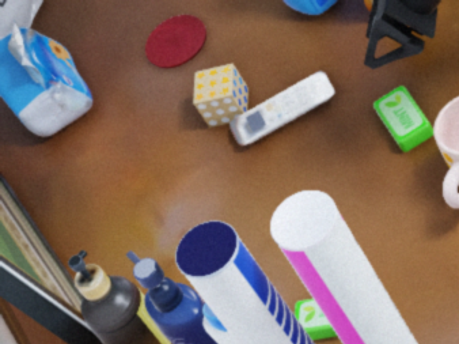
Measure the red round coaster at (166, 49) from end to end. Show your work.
Actual size ≈ 9.0 cm
Edges: (146, 56), (204, 27)
Size in pixels = √((204 - 146)² + (56 - 27)²) = 65 px
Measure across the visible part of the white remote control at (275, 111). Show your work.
Actual size ≈ 14.3 cm
Edges: (234, 135), (329, 81)
Size in pixels = √((329 - 234)² + (135 - 81)²) = 109 px
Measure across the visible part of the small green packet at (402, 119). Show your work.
Actual size ≈ 4.7 cm
Edges: (388, 129), (419, 108)
Size in pixels = √((419 - 388)² + (129 - 108)²) = 37 px
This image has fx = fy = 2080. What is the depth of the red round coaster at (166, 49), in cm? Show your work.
Depth = focal length × actual size / size in pixels = 2080 × 9.0 / 65 = 288.0 cm
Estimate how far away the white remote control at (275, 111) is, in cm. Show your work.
Depth = focal length × actual size / size in pixels = 2080 × 14.3 / 109 = 272.9 cm
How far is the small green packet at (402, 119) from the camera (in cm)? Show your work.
Depth = focal length × actual size / size in pixels = 2080 × 4.7 / 37 = 264.2 cm
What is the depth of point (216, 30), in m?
2.850
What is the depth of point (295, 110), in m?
2.698
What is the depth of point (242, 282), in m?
2.123
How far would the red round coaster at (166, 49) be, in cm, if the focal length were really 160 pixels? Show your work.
Depth = focal length × actual size / size in pixels = 160 × 9.0 / 65 = 22.2 cm
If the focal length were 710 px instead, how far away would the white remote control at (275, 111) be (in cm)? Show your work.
Depth = focal length × actual size / size in pixels = 710 × 14.3 / 109 = 93.1 cm
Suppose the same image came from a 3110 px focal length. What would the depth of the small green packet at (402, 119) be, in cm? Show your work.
Depth = focal length × actual size / size in pixels = 3110 × 4.7 / 37 = 395.1 cm
